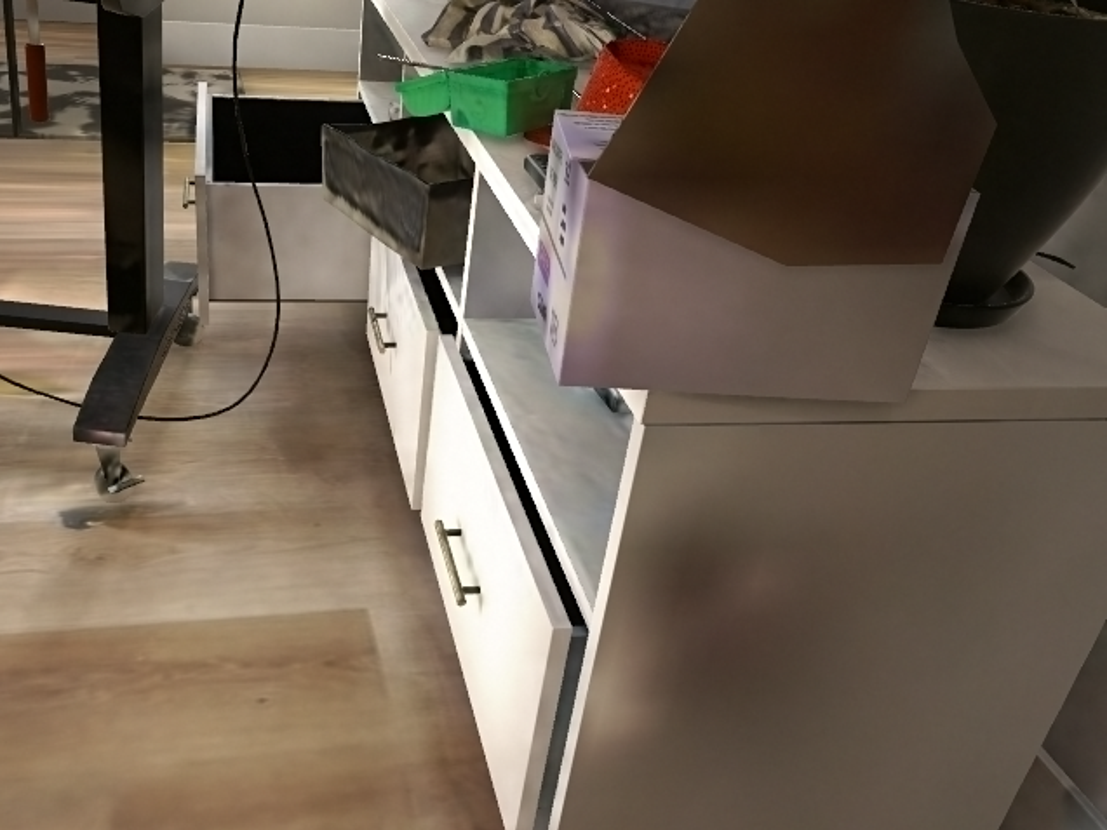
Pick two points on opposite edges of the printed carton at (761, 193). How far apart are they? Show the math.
Actual size ≈ 26.2 cm
Endpoints: (544, 183), (976, 204)
Apparent size = √((976 - 544)² + (204 - 183)²) = 433 px
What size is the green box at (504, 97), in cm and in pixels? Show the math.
Actual size ≈ 18.2 cm
Endpoints: (414, 114), (574, 85)
Apparent size = √((574 - 414)² + (114 - 85)²) = 163 px
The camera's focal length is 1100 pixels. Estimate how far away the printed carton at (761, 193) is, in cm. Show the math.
Distance from the camera = focal length × actual size / apparent size = 1100 × 26.2 / 433 = 66.6 cm
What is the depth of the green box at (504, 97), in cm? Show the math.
Distance from the camera = focal length × actual size / apparent size = 1100 × 18.2 / 163 = 122.8 cm
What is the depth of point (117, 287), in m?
1.631
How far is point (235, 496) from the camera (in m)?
1.611
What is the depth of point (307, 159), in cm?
219.1
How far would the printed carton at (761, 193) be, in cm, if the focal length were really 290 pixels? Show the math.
Distance from the camera = focal length × actual size / apparent size = 290 × 26.2 / 433 = 17.5 cm
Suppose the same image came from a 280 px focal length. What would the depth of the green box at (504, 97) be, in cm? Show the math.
Distance from the camera = focal length × actual size / apparent size = 280 × 18.2 / 163 = 31.3 cm
